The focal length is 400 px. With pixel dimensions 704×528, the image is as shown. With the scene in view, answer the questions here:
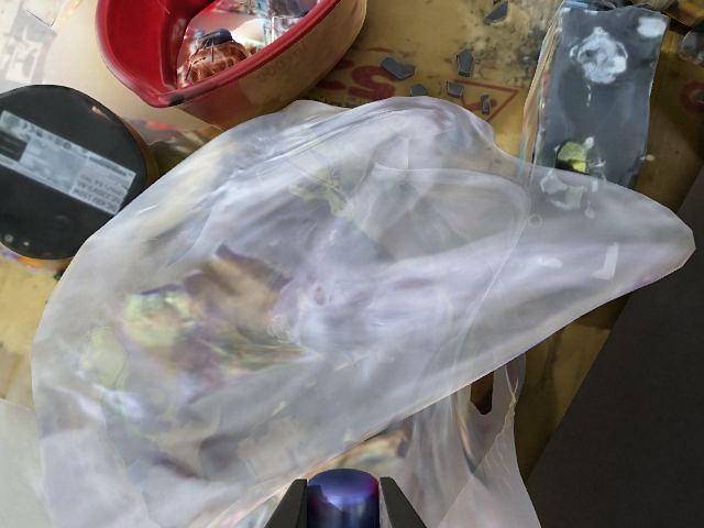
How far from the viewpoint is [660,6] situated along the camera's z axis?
0.911 feet

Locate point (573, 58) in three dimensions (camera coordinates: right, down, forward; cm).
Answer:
(14.5, -13.5, 26.0)

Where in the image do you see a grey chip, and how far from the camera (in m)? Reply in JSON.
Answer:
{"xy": [465, 64], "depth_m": 0.303}

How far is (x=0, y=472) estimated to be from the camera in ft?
1.16

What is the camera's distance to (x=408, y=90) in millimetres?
314

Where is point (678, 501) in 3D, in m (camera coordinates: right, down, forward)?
(0.119, 0.087, 0.145)

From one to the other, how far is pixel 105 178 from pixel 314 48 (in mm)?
178

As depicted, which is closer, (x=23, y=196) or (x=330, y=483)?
(x=330, y=483)

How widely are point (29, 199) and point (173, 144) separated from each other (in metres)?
0.11

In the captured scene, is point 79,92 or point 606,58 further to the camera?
point 79,92

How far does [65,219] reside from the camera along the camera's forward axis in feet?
0.95

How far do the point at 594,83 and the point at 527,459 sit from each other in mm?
259

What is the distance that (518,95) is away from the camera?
301 mm

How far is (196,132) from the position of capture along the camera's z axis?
33.6cm

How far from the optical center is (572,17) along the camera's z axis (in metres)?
0.27

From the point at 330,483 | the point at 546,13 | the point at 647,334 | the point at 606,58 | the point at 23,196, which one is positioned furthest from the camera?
the point at 546,13

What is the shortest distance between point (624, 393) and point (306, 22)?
277 mm

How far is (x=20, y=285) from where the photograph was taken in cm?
35.1
